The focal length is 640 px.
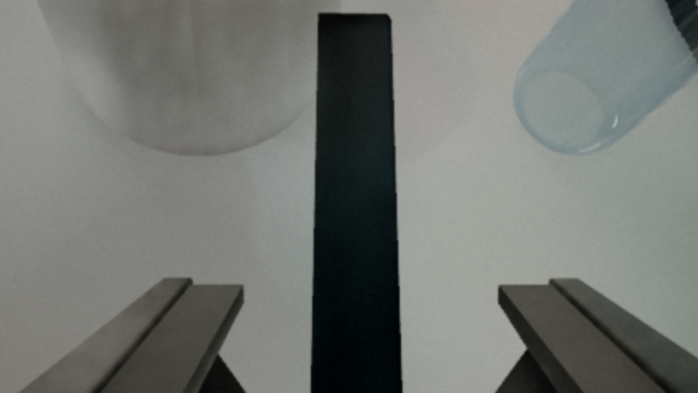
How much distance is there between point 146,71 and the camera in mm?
201

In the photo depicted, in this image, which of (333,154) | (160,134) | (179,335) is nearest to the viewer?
(179,335)

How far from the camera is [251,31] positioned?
19.1 centimetres

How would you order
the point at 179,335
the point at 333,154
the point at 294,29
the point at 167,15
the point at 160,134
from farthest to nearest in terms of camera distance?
the point at 160,134
the point at 294,29
the point at 167,15
the point at 333,154
the point at 179,335

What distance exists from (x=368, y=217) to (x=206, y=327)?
33 mm

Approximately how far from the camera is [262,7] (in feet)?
0.606

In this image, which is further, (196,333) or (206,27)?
(206,27)

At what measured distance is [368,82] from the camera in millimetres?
108

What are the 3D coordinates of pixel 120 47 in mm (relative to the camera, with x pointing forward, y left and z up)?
(193, 69, 44)

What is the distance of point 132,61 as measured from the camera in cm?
19.8

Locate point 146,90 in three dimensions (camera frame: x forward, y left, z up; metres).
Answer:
(0.211, 0.066, 0.034)

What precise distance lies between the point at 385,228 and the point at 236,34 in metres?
0.112

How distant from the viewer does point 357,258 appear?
97 mm

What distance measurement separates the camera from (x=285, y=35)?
7.95 inches

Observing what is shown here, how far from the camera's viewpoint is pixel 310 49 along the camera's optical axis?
22.2 cm

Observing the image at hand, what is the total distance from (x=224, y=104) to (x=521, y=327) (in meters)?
0.162

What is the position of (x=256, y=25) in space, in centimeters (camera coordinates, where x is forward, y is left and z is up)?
(19.0, 2.7, 5.0)

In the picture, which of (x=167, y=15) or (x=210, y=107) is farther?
(x=210, y=107)

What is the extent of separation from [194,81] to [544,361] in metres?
0.161

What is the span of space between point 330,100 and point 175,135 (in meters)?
0.146

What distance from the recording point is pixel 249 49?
7.79 inches

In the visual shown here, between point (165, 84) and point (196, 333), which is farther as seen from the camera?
point (165, 84)
